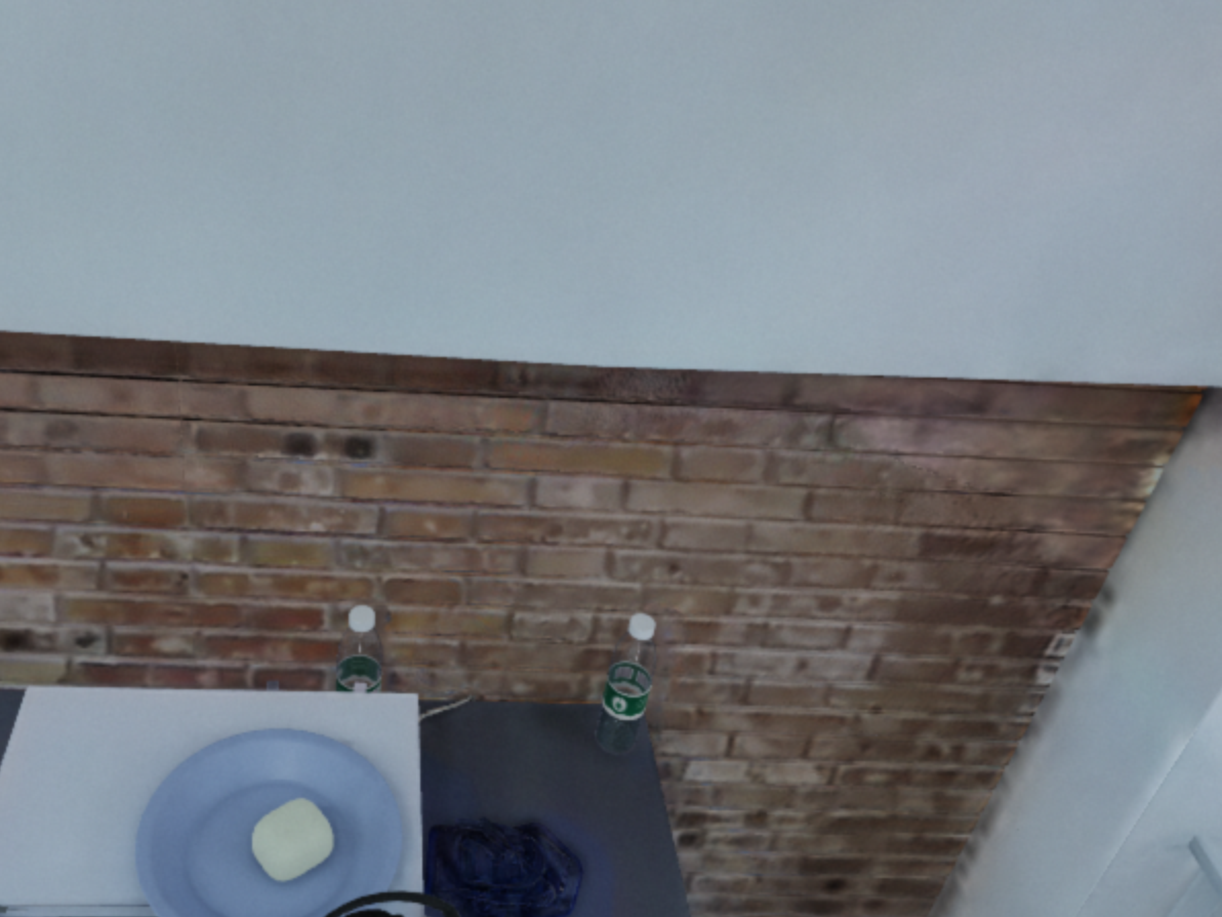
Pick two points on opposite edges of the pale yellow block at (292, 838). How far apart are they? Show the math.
Real size ≈ 7.7 cm
Endpoints: (258, 860), (325, 818)
Apparent size = sqrt((325 - 258)^2 + (860 - 818)^2) = 79 px
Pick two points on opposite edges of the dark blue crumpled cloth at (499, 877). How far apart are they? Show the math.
Real size ≈ 19.6 cm
Endpoints: (426, 870), (579, 886)
Apparent size = sqrt((579 - 426)^2 + (886 - 870)^2) = 154 px
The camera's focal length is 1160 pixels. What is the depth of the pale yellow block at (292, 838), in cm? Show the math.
Depth = focal length * real size / apparent size = 1160 * 7.7 / 79 = 113.1 cm
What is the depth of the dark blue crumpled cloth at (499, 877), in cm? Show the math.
Depth = focal length * real size / apparent size = 1160 * 19.6 / 154 = 147.6 cm
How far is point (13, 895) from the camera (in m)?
1.133
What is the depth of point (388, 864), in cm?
116.4
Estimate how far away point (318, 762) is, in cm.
127.3
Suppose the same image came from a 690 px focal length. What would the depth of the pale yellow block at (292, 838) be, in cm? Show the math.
Depth = focal length * real size / apparent size = 690 * 7.7 / 79 = 67.3 cm
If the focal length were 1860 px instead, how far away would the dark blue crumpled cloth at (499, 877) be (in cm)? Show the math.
Depth = focal length * real size / apparent size = 1860 * 19.6 / 154 = 236.7 cm
